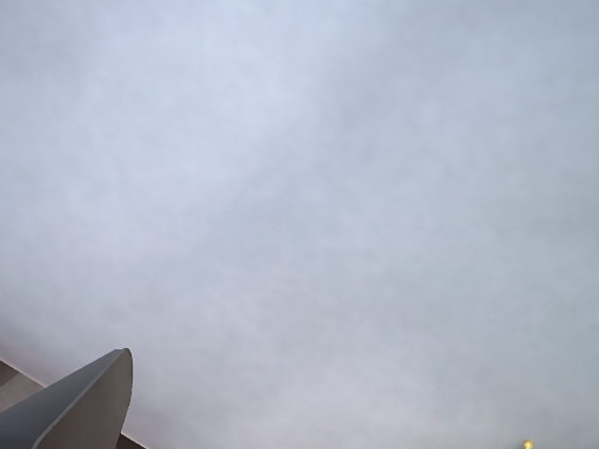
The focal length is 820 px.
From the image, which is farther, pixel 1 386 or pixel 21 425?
pixel 1 386

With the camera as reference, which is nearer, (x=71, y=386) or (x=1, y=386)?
(x=71, y=386)

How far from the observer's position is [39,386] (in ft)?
2.320

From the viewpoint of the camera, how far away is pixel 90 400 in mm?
91

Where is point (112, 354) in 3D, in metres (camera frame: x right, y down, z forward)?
(-0.023, 0.016, 0.104)

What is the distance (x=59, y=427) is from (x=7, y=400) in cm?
69.0

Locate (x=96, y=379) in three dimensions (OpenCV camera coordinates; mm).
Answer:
(-23, 17, 93)

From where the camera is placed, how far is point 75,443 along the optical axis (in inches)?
3.36

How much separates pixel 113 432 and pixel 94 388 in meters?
0.011

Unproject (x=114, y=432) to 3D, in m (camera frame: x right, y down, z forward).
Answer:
(-0.023, 0.025, 0.101)

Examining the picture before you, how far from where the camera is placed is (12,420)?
0.080 m

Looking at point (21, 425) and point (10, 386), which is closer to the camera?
point (21, 425)

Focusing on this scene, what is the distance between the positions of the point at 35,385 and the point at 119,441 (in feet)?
0.282

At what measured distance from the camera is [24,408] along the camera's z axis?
84 mm

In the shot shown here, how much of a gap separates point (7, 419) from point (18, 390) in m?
0.679

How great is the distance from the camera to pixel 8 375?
0.716m

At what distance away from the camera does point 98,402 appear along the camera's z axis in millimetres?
94

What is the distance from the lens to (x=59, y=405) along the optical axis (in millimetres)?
85

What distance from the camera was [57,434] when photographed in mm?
80
